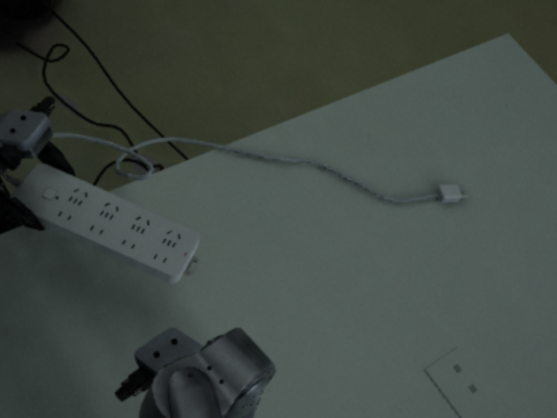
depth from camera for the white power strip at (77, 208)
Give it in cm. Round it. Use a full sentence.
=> The distance from the camera to the white power strip at (77, 208) comes out to 86 cm.
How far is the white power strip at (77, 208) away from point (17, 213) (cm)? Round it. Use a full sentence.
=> The segment joining the white power strip at (77, 208) and point (17, 213) has a length of 6 cm.
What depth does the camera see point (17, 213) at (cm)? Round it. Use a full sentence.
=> The range from the camera to point (17, 213) is 83 cm.
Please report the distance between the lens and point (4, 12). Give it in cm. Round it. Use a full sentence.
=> The camera is separated from point (4, 12) by 201 cm.
